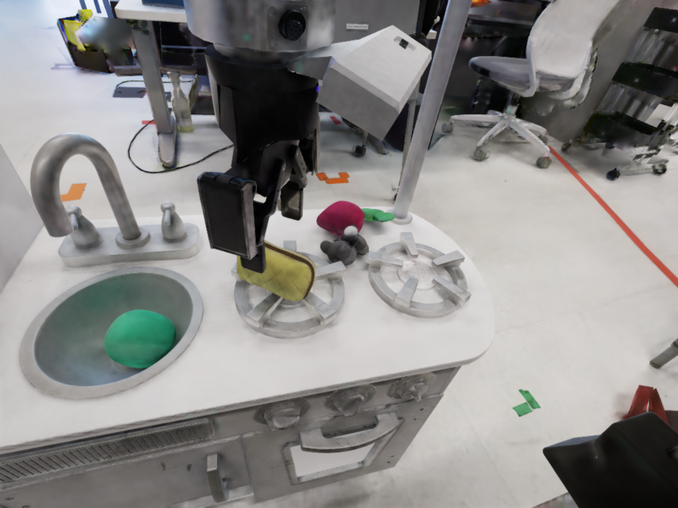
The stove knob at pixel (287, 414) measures 1.0 in across.
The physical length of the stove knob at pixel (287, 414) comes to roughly 1.4 in.
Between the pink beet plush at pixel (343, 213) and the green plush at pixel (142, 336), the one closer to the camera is the green plush.
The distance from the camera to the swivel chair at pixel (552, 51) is 63.8 in.
